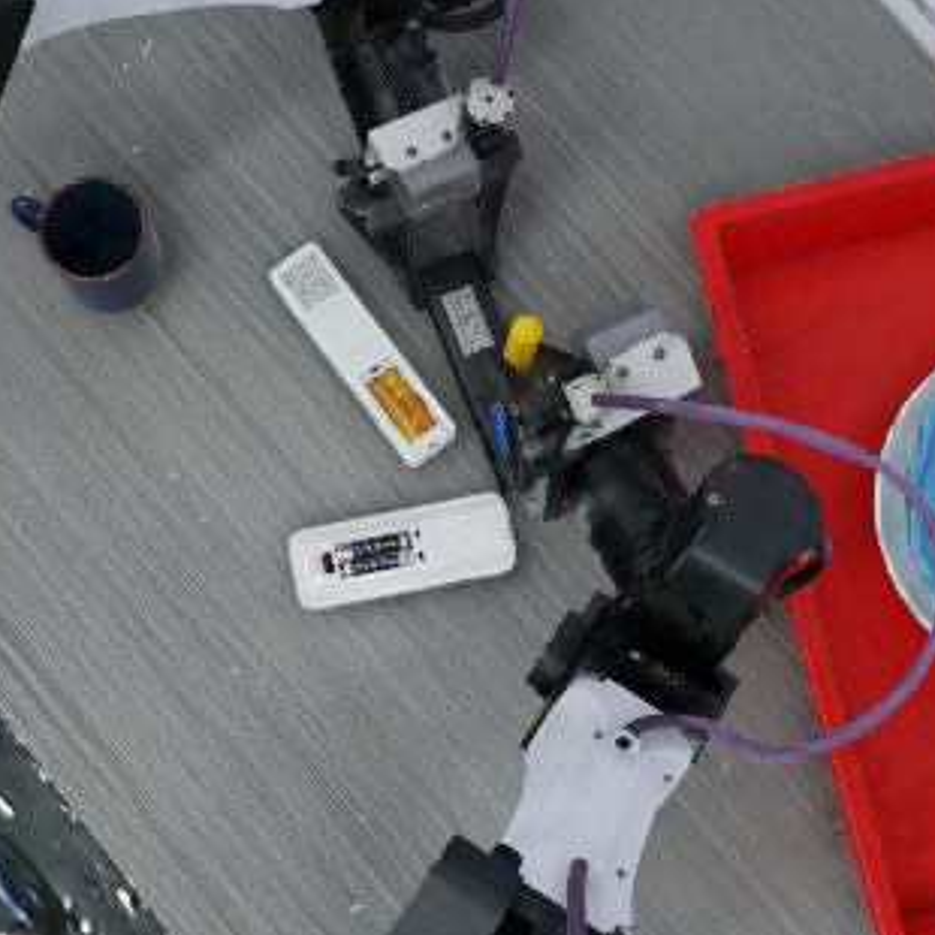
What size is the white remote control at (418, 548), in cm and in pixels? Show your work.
Physical span ≈ 13.1 cm
Edges: (293, 573), (509, 530)
Span in pixels = √((509 − 293)² + (573 − 530)²) = 220 px
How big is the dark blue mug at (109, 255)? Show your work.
Physical span ≈ 8.4 cm
Edges: (61, 187), (144, 303)
Span in pixels = √((144 − 61)² + (303 − 187)²) = 143 px
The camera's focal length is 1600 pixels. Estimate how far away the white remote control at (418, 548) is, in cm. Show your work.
Depth = focal length × physical span ÷ span in pixels = 1600 × 13.1 ÷ 220 = 95.3 cm
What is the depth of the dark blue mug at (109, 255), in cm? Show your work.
Depth = focal length × physical span ÷ span in pixels = 1600 × 8.4 ÷ 143 = 94.0 cm
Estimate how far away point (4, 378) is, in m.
1.002
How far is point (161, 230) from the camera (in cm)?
100.7
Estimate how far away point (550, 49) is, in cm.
100.6
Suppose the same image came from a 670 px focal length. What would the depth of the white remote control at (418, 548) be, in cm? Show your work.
Depth = focal length × physical span ÷ span in pixels = 670 × 13.1 ÷ 220 = 39.9 cm
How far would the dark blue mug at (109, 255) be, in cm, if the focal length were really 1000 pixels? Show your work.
Depth = focal length × physical span ÷ span in pixels = 1000 × 8.4 ÷ 143 = 58.7 cm
